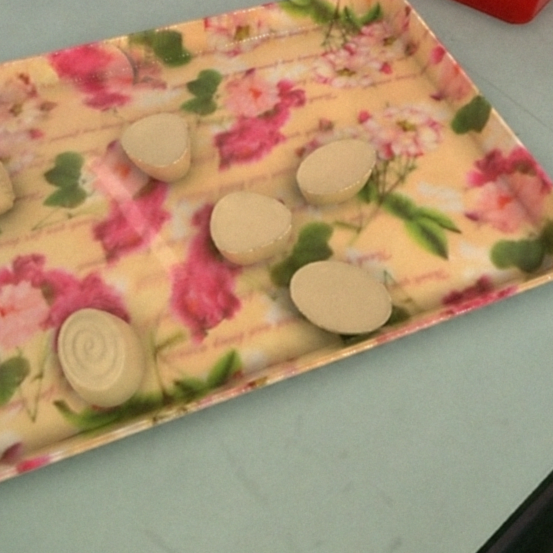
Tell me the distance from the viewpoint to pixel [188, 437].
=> It's about 6.9 in away.
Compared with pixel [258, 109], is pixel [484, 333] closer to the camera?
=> yes
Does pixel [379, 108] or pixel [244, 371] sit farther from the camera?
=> Pixel [379, 108] is farther.
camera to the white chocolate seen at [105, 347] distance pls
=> It's about 6.8 in away.
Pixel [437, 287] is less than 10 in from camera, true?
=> yes
